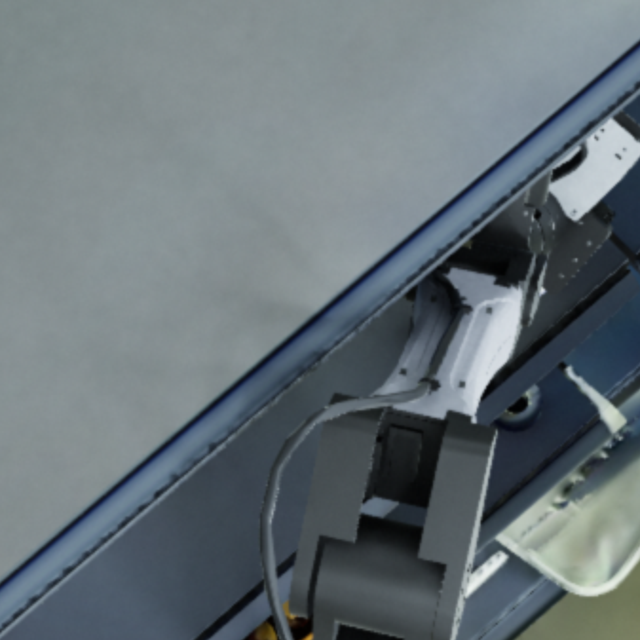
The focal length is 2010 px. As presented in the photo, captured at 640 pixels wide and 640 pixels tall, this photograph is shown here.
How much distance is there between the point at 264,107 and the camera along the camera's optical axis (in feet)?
3.810

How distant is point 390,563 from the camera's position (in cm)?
107.0

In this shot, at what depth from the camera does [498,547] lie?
7.421 feet

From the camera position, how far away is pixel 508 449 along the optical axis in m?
1.902

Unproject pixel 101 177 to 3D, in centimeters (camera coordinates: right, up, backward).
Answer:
(-12.5, 8.1, -115.5)

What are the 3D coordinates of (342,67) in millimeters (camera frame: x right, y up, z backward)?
(13, 145, -1166)

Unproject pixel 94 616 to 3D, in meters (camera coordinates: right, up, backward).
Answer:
(-0.167, -0.219, -1.480)

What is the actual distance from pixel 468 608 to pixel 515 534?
0.100m

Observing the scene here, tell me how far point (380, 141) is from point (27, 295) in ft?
0.714

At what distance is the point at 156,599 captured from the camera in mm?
1481

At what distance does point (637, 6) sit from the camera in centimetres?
116.4

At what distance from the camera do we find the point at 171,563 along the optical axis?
58.61 inches

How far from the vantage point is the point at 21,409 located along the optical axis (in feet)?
3.654

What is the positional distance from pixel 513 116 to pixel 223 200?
171mm

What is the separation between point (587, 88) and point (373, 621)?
32.7 cm

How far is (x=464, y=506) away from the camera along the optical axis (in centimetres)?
105.9
